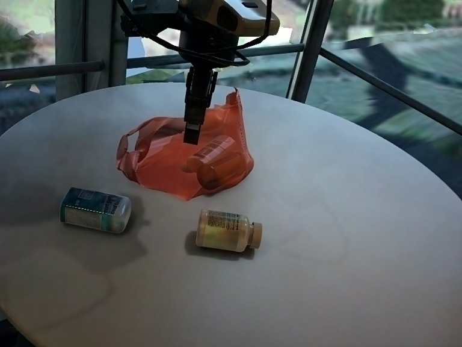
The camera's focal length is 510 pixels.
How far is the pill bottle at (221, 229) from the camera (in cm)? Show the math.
True size ≈ 8.3 cm
Opposite edges: (198, 227), (253, 234)
Apparent size = √((253 - 198)² + (234 - 227)²) = 55 px
Distance = focal length × true size / apparent size = 510 × 8.3 / 55 = 77.0 cm
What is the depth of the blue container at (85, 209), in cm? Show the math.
True size ≈ 10.1 cm
Opposite edges: (60, 203), (129, 216)
Apparent size = √((129 - 60)² + (216 - 203)²) = 70 px
Distance = focal length × true size / apparent size = 510 × 10.1 / 70 = 73.6 cm
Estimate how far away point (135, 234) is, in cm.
76.9
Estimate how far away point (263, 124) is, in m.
1.156
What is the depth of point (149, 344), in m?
0.609
